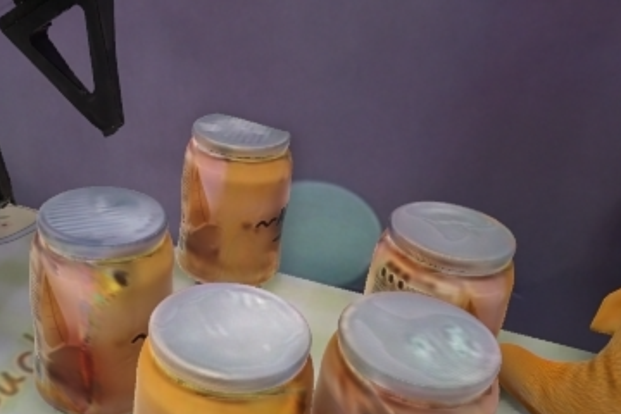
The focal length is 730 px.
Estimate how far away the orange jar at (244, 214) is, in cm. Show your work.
Real span ≈ 6.1 cm
Opposite edges: (181, 208), (284, 219)
Span in the image = √((284 - 181)² + (219 - 208)²) = 104 px
Depth = focal length × real span / span in the image = 730 × 6.1 / 104 = 42.8 cm
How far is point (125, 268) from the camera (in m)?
0.301
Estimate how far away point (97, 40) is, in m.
0.336
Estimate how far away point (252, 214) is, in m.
0.413
